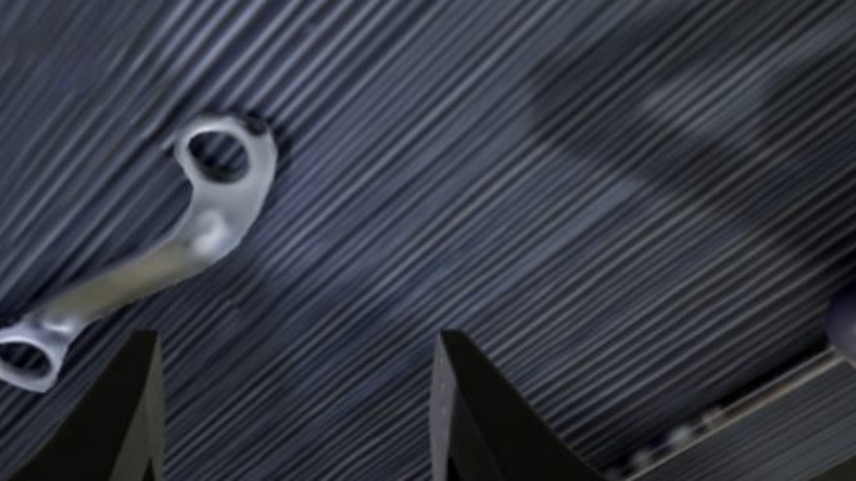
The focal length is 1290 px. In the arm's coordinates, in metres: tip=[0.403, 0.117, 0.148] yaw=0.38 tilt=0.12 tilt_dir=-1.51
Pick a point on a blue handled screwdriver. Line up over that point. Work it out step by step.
Blue handled screwdriver: at (853, 326)
Spot straight below the gripper: (306, 75)
Offset right in the picture ≈ 0.089 m
Offset up in the picture ≈ -0.040 m
Picture right, in the arm's axes = (cos(yaw), sin(yaw)) = (cos(0.38), sin(0.38)) = (0.929, 0.371)
Picture up, in the arm's axes = (-sin(yaw), cos(yaw)) = (-0.371, 0.929)
Move = offset right · picture right + offset up · picture up = 0.089 · (0.929, 0.371) + (-0.040) · (-0.371, 0.929) = (0.098, -0.004) m
Target = tip + move = (0.403, 0.117) + (0.098, -0.004) = (0.501, 0.113) m
Length of the move = √(0.098² + (-0.004)²) = 0.098 m
Lined up before moving (within 0.02 m)? 0.098 ≥ 0.02, so no
